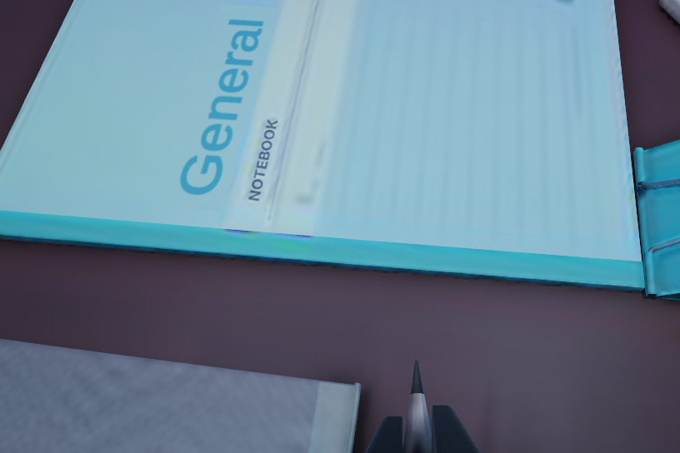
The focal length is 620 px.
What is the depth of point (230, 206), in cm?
19.7
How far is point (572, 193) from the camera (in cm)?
19.8
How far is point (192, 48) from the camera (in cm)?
23.0
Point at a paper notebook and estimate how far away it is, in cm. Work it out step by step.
Pixel: (137, 85)
Opposite edges: (39, 72), (626, 119)
Apparent size = sqrt((626 - 39)^2 + (119 - 72)^2) = 589 px
Actual size: about 20.8 cm
Depth = focal length * actual size / apparent size = 620 * 20.8 / 589 = 21.9 cm
